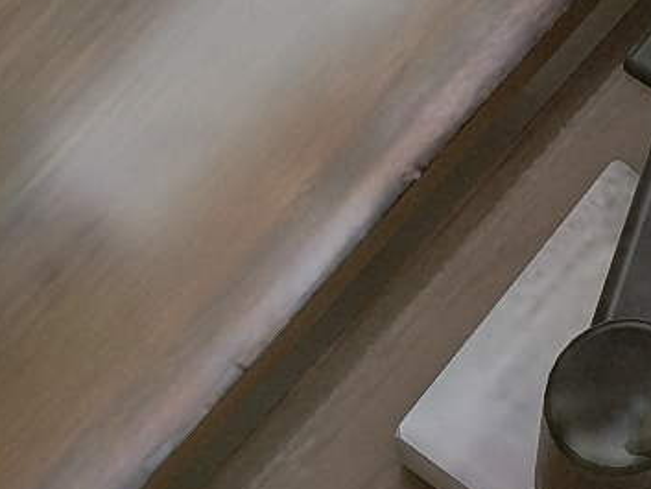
As far as I can tell, point (26, 95) is 103.8 centimetres from the camera.
The distance from point (395, 39) to point (587, 408) is 28.2 centimetres.
The estimated depth of point (314, 427) from the camera is 100.4 centimetres.
From the lens, point (142, 262) is about 100.0 centimetres away.
The estimated distance from point (26, 95) to point (314, 427) is 18.3 centimetres.
The camera is separated from point (375, 275) by 195.2 centimetres.
The direct distance between point (142, 262) and point (375, 275) works out to 96.0 centimetres.
Measured from the camera, point (395, 39) is 103.5 centimetres away.
